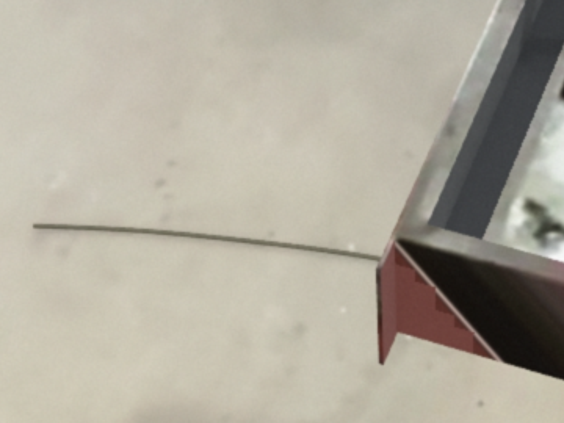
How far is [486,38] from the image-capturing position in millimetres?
1665

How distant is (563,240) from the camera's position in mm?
1605

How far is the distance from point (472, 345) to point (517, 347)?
0.040 metres

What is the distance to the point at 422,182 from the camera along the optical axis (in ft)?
5.176

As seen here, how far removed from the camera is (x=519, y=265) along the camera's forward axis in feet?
5.001

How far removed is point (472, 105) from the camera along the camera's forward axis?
5.322ft

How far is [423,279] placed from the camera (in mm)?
1570

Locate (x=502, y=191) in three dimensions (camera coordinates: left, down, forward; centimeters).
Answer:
(-17.4, -1.5, 163.8)

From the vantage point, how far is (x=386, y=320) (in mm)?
1592

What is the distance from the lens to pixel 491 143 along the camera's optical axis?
166.9 centimetres

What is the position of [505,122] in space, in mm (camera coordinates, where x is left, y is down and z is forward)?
(-181, -72, 1681)

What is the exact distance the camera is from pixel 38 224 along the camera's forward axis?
259.8 centimetres

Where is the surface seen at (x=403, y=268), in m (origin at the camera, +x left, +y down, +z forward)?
(-0.092, 0.043, 1.569)
